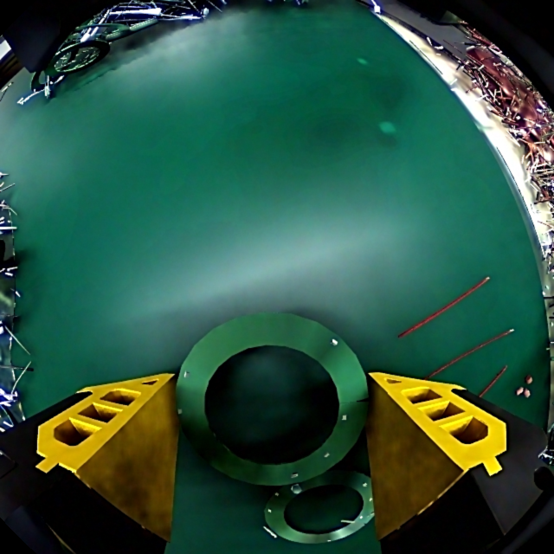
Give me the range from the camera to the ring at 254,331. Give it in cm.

8.0 centimeters.

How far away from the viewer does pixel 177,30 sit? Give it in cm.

14.6 centimeters.

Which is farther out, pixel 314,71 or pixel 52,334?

Pixel 314,71.

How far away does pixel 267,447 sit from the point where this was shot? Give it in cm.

10.6 centimeters.

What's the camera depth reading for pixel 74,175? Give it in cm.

12.5 centimeters.

